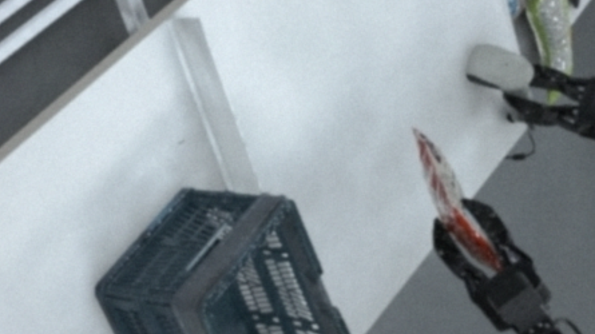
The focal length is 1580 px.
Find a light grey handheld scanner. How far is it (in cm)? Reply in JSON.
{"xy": [488, 68], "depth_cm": 242.4}
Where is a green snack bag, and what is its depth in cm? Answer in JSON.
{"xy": [548, 28], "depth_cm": 257.8}
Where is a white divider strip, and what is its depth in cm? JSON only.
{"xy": [242, 166], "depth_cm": 196.6}
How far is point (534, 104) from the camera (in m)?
2.45
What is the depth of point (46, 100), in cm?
278.5
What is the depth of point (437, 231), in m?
2.00
